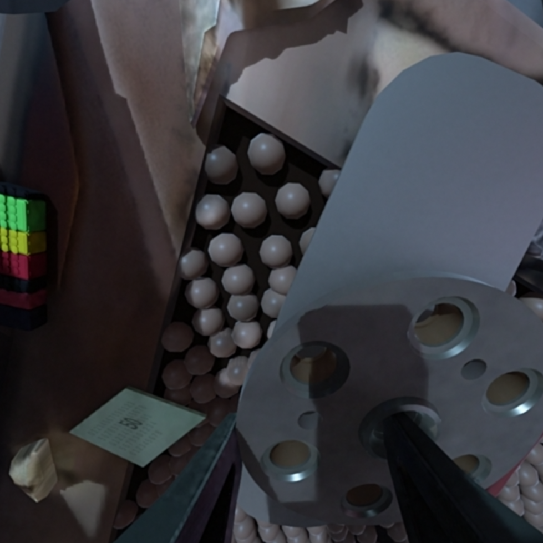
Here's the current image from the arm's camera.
The camera is separated from the surface at column 345, row 244 by 9.7cm.
Along the camera's viewing axis, the grey metal disc located at column 484, row 378 is 7.3cm out.
The distance from the camera to the pale green paper located at column 135, row 413 comes out to 17.3cm.
The multicoloured striped block located at column 19, row 265 has a depth from the camera of 13.8cm.
From the grey metal disc located at column 484, row 378 to the multicoloured striped block located at column 19, row 265 it is 21.3cm.
The distance from the camera to the surface at column 328, row 228 comes out to 9.6cm.
Looking through the camera, the surface at column 375, row 140 is about 8.6cm away.
